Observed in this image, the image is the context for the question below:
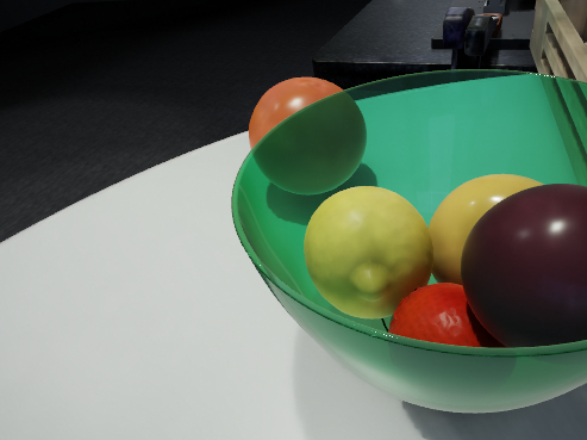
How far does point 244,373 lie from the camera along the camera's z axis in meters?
0.195

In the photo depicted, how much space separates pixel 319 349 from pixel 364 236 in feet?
0.215

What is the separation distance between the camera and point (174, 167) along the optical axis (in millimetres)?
343

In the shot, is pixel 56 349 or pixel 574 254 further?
pixel 56 349

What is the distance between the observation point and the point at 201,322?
8.73 inches

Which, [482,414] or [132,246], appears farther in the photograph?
[132,246]

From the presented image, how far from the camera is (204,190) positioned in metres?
0.312

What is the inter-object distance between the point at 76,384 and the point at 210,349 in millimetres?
62

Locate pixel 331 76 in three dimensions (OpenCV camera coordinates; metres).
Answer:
(0.050, -0.186, 0.570)

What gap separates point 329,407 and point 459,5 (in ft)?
1.972

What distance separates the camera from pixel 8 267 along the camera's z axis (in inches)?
11.25

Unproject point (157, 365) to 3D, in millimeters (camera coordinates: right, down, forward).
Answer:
(-62, 67, 207)

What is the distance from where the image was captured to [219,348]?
208mm

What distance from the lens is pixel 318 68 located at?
0.571 meters

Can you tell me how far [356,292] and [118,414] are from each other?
0.382ft

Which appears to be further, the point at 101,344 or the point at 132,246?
the point at 132,246

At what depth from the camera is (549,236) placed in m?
0.107
